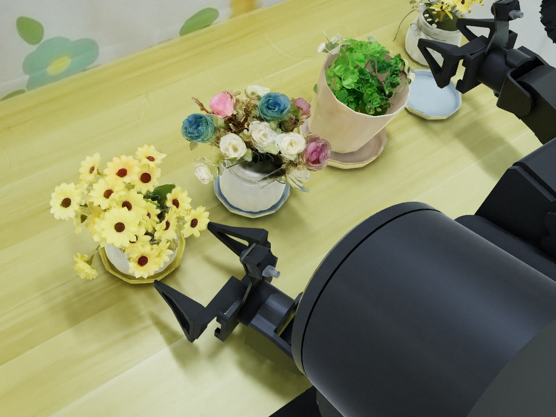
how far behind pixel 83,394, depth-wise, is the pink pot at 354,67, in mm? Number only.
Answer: 169
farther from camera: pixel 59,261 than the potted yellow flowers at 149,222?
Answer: Yes.
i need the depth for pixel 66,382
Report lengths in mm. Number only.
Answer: 713
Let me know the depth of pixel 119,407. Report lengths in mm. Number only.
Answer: 706
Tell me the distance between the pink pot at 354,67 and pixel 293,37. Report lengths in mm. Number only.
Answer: 251
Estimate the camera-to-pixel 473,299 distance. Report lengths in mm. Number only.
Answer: 271
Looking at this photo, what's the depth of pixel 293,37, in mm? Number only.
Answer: 1093
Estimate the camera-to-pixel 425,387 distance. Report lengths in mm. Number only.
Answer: 262
